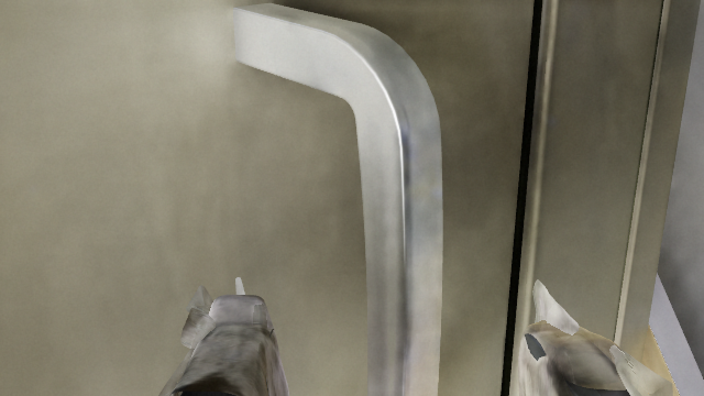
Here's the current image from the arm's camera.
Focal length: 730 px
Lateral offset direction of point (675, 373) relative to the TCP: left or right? Right, as far as I can tell.
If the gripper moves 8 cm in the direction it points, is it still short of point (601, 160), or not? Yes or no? Yes.
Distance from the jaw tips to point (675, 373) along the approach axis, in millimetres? 208 mm in the pointing direction.
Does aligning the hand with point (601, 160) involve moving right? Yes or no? Yes.
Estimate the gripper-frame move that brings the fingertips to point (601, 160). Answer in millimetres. Move the gripper 71 mm to the right, 21 mm up and 125 mm forward.
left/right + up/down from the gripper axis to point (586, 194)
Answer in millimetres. The alignment correction needed for point (586, 194) in the end effector's frame is 65 mm to the right and 11 mm up.
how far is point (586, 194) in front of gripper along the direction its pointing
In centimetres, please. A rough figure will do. That'd be 12 cm.
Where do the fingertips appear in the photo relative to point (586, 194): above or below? The fingertips appear below point (586, 194) in the photo.
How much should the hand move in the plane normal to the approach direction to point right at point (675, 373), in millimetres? To center point (675, 373) on the tool axis, the gripper moves 136 mm to the right and 78 mm down.
